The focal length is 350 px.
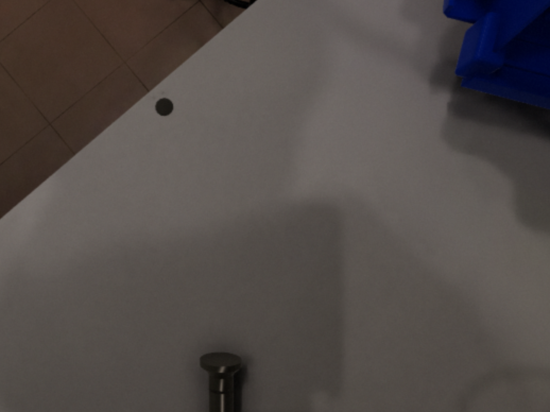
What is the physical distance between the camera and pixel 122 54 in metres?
1.103

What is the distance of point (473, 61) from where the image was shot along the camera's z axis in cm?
13.3

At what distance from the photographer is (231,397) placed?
0.116m

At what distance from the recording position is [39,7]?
3.468ft

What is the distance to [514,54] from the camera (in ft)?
0.462

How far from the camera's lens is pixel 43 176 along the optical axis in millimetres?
977

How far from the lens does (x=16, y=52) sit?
101.5 centimetres
